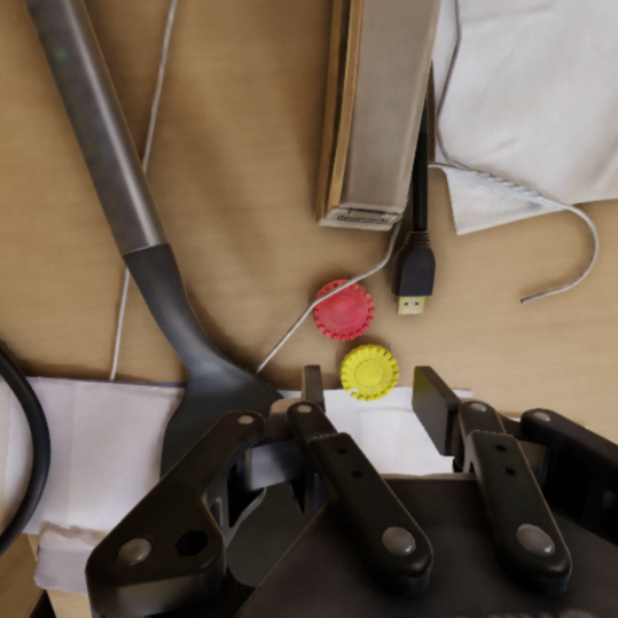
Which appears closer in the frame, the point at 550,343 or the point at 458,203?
the point at 458,203

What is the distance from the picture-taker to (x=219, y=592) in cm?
7.2

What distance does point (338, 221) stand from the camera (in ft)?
0.569

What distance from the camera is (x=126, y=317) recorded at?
192 millimetres

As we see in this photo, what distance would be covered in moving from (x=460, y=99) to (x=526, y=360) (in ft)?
0.474

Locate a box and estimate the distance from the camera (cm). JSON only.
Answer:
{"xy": [382, 16], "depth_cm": 12.3}

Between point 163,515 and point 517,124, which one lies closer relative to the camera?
point 163,515

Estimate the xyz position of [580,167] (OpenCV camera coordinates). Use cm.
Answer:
(13.5, -7.0, 17.9)

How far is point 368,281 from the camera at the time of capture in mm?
193

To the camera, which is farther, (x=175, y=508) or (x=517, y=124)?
(x=517, y=124)

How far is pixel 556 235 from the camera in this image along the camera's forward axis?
191 mm

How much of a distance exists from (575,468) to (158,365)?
184 mm

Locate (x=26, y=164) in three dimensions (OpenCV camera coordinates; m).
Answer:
(-0.127, -0.066, 0.171)

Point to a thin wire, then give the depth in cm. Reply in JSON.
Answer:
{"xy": [459, 21], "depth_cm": 15.9}

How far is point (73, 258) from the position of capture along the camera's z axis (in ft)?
0.601

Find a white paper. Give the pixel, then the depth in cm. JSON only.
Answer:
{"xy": [125, 422], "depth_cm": 19.9}

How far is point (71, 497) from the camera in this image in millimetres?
197

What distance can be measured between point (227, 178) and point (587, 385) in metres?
0.234

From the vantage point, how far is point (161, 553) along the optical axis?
0.229 feet

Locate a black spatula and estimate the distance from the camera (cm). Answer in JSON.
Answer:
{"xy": [88, 75], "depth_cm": 13.9}

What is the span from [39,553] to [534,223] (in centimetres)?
30.7
